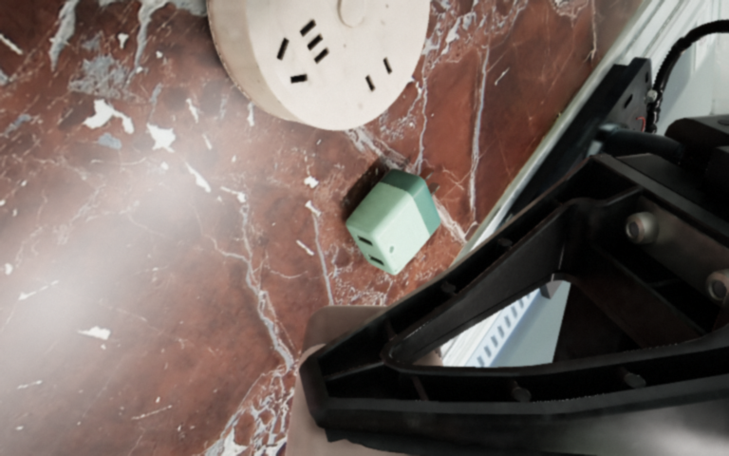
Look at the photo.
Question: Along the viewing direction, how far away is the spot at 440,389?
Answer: 0.086 metres

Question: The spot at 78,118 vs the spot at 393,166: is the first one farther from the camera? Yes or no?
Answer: no

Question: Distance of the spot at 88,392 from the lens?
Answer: 0.225 metres

